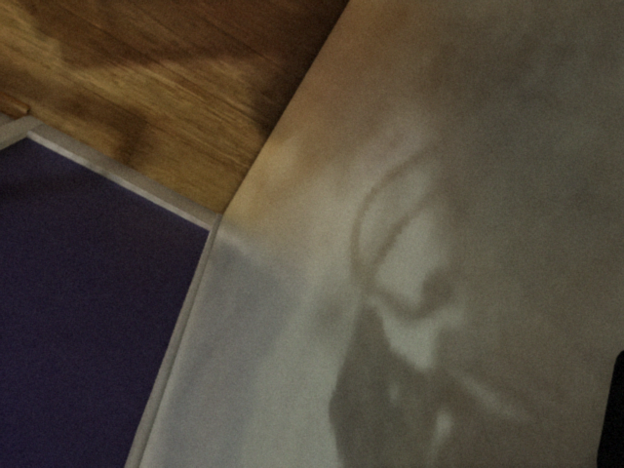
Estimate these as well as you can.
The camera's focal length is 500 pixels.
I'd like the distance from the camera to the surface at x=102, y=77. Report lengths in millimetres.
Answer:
~1161 mm
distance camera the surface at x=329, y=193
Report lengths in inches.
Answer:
~17.1 in
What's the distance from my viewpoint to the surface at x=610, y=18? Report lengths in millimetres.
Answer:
~188 mm
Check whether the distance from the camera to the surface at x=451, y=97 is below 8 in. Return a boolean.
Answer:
false
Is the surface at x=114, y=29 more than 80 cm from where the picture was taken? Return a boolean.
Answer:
true
